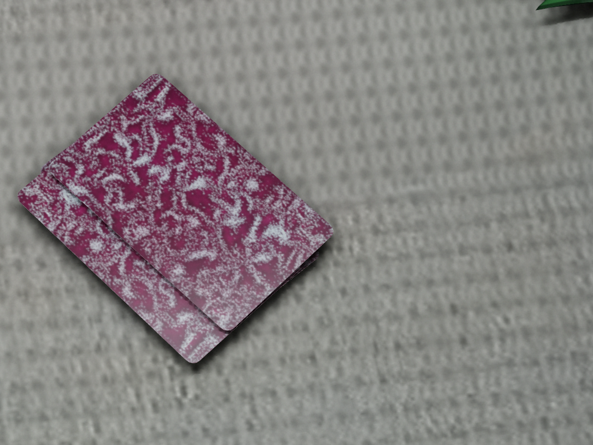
Q1. Could you estimate how far the spot at (324, 208) is from the camera, in cm?
A1. 92.8

Q2. Report the point-to-point distance between the pink playing cards near (150, 195) and the spot at (464, 194). (Unit: cm)
A2. 11.2

Q3. Give the depth of the pink playing cards near (150, 195) relative to the camera. (Unit: cm)
A3. 91.2

Q4. Give the depth of the spot at (372, 169) relative to the camera. (Unit: cm)
A4. 93.8

Q5. Could you estimate how far the spot at (483, 268) is from the camera, in cm?
A5. 92.6

Q6. If I'm looking through this camera, how far away is the spot at (327, 246), in cm?
A6. 92.2

Q7. Estimate depth: the spot at (464, 194). (Unit: cm)
A7. 93.8

